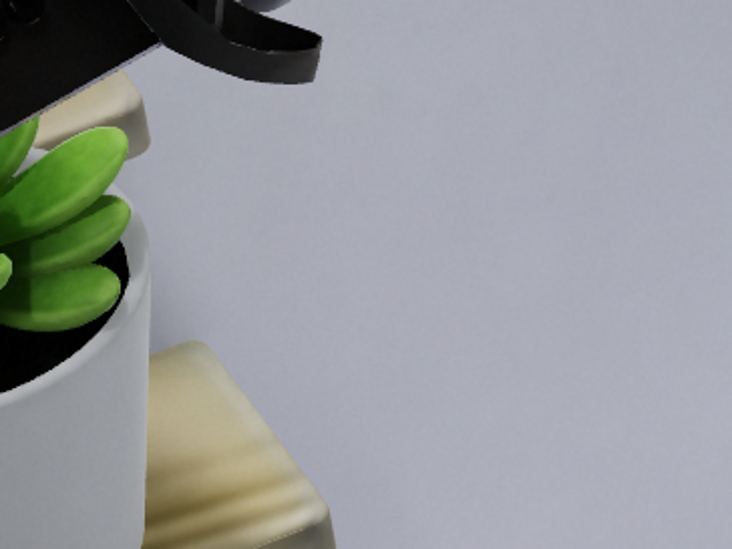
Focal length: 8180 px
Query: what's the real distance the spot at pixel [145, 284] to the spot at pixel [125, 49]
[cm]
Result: 16 cm
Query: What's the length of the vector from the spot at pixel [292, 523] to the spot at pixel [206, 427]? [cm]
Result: 3 cm
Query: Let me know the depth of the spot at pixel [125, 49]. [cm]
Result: 107 cm
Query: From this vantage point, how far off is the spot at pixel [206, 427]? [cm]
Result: 128 cm
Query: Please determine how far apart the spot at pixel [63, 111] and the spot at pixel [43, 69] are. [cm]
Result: 21 cm
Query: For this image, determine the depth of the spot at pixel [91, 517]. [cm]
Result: 124 cm
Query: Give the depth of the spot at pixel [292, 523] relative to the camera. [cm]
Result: 126 cm
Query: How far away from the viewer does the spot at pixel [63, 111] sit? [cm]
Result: 128 cm
